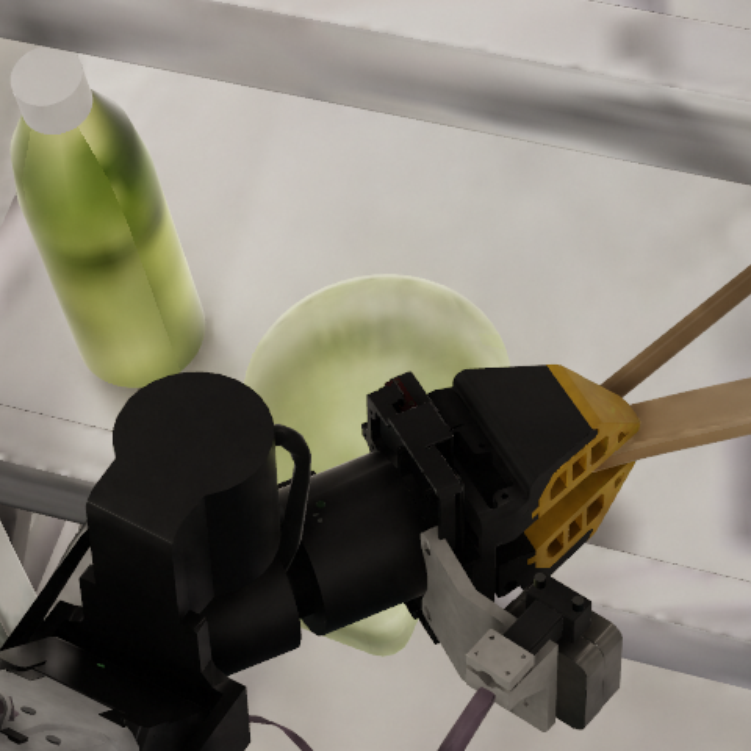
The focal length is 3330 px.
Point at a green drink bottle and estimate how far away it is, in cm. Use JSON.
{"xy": [133, 332], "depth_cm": 156.6}
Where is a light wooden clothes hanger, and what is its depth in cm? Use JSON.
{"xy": [686, 427], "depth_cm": 126.2}
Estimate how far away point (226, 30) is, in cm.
119.9
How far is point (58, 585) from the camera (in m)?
1.207
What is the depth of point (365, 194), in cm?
164.8
